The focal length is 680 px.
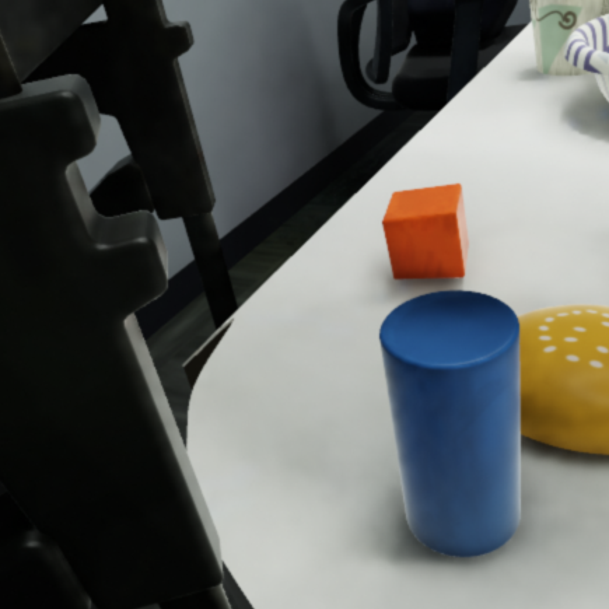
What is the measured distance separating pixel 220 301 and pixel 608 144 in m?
0.218

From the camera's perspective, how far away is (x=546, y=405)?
182mm

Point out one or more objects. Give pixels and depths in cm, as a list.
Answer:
- orange block [415, 242]: 26.5 cm
- blue cylinder block [471, 478]: 14.4 cm

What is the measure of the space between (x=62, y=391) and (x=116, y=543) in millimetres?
35

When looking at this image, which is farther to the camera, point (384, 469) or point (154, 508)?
point (384, 469)

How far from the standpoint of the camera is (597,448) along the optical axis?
0.176 m

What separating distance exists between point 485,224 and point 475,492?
183 millimetres

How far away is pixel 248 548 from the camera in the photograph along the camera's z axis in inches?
6.87

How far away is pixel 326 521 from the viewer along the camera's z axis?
0.177 m

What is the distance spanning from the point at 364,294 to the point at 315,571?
13.2 centimetres

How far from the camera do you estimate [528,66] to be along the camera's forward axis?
1.667 feet

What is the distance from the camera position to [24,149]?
88 mm

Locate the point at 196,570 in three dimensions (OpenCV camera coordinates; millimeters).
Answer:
(-21, 52, 130)

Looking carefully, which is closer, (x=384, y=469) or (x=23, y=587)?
(x=23, y=587)

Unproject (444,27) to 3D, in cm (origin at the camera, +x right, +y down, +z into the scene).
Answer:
(32.6, -63.7, 160.5)

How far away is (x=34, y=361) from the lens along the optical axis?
0.102 metres

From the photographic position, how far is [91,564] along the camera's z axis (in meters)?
0.124

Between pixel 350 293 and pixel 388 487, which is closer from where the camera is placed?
pixel 388 487
